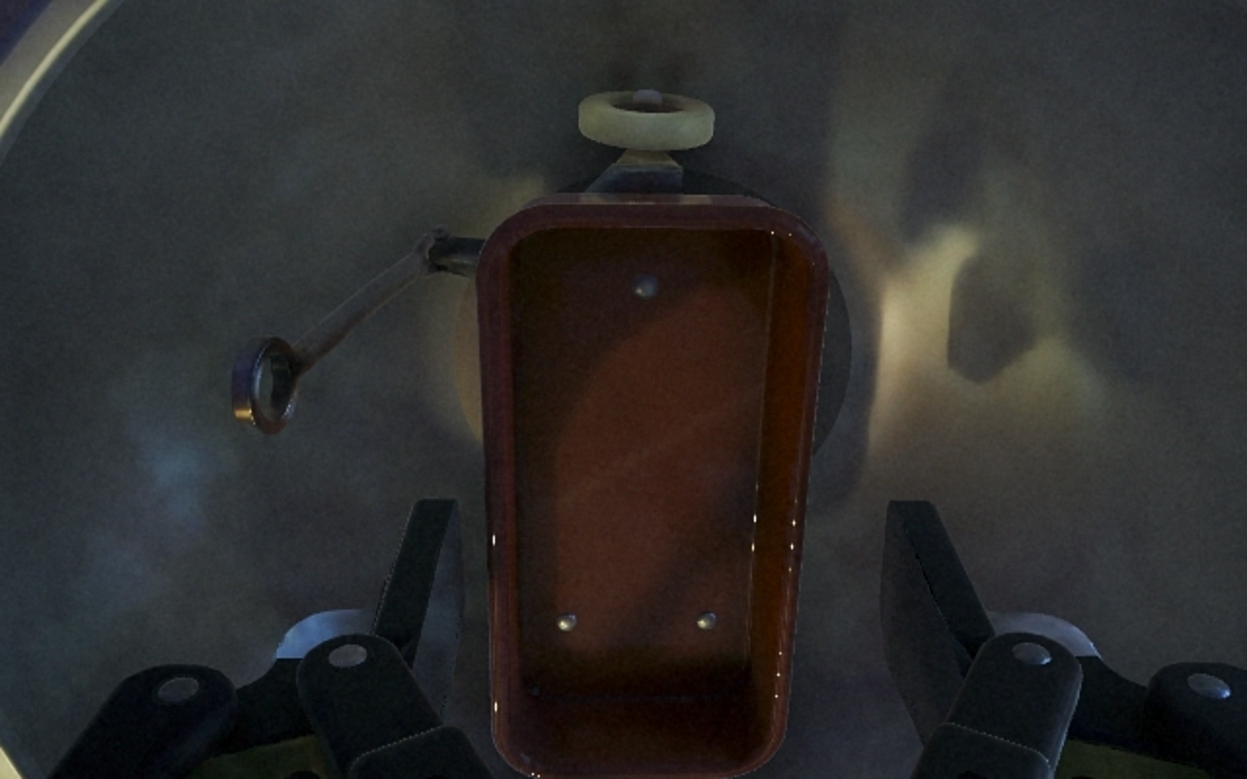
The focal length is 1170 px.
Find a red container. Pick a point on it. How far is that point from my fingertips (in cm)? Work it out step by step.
Where the fingertips would meet: pixel (671, 536), depth ≈ 19.0 cm
Red container: pixel (679, 507), depth ≈ 19.8 cm
Forward = object depth - fingertip depth = 19.8 - 19.0 = 0.8 cm
Right of the fingertips ≈ 0.2 cm
Down from the fingertips ≈ -0.4 cm
Total distance = √(forward² + right² + down²) = √(0.8² + 0.2² + (-0.4)²) = 0.9 cm
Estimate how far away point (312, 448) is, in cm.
20.9
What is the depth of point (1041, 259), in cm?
19.1
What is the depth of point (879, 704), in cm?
22.1
